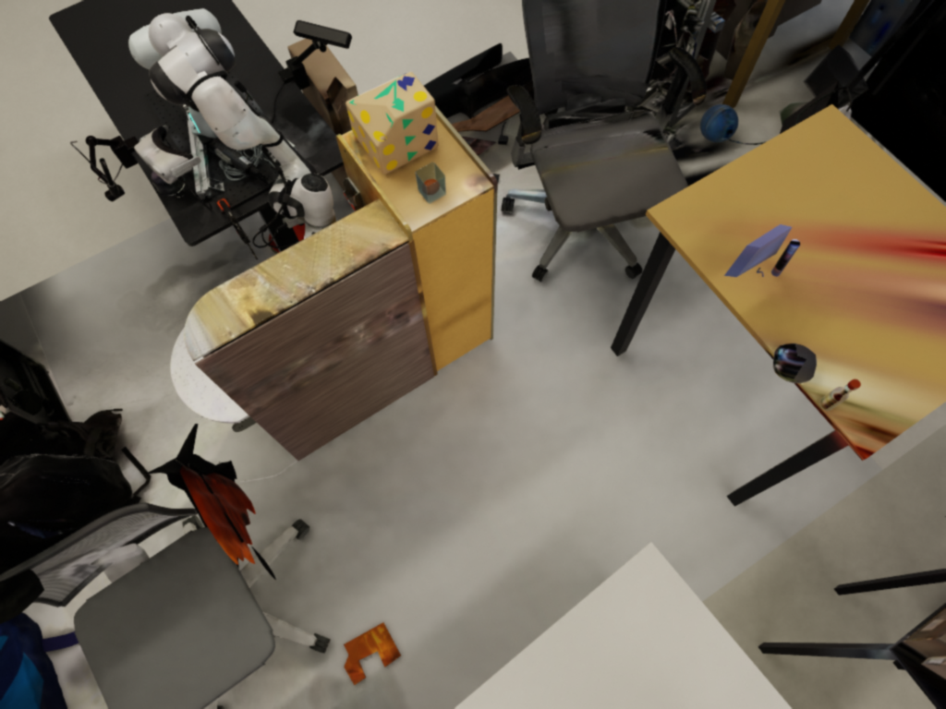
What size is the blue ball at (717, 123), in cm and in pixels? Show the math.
True size ≈ 16.0 cm
Edges: (700, 123), (738, 123)
Size in the image = 738 − 700 = 38 px
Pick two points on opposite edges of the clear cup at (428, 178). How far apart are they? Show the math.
True size ≈ 9.3 cm
Edges: (422, 167), (440, 198)
Size in the image = √((440 − 422)² + (198 − 167)²) = 36 px
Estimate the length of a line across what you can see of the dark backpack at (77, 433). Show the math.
True size ≈ 28.0 cm
Edges: (39, 433), (117, 433)
Size in the image = 117 − 39 = 78 px
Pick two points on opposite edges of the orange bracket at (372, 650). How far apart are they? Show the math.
True size ≈ 18.3 cm
Edges: (344, 667), (393, 639)
Size in the image = √((393 − 344)² + (667 − 639)²) = 56 px
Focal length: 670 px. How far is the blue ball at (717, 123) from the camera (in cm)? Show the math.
Distance = focal length × true size / size in the image = 670 × 16.0 / 38 = 282.1 cm
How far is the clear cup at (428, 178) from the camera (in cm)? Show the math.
Distance = focal length × true size / size in the image = 670 × 9.3 / 36 = 173.1 cm
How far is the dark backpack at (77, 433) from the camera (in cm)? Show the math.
Distance = focal length × true size / size in the image = 670 × 28.0 / 78 = 240.5 cm
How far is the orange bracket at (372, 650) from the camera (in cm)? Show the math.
Distance = focal length × true size / size in the image = 670 × 18.3 / 56 = 218.9 cm
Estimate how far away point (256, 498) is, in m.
2.50
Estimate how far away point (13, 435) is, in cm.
227.0
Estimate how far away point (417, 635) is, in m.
2.30
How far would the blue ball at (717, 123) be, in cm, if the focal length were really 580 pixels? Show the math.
Distance = focal length × true size / size in the image = 580 × 16.0 / 38 = 244.2 cm
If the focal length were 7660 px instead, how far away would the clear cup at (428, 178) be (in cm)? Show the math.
Distance = focal length × true size / size in the image = 7660 × 9.3 / 36 = 1978.8 cm
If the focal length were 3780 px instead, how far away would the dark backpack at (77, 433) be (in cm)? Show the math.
Distance = focal length × true size / size in the image = 3780 × 28.0 / 78 = 1356.9 cm
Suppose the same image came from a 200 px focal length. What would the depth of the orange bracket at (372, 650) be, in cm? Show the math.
Distance = focal length × true size / size in the image = 200 × 18.3 / 56 = 65.4 cm
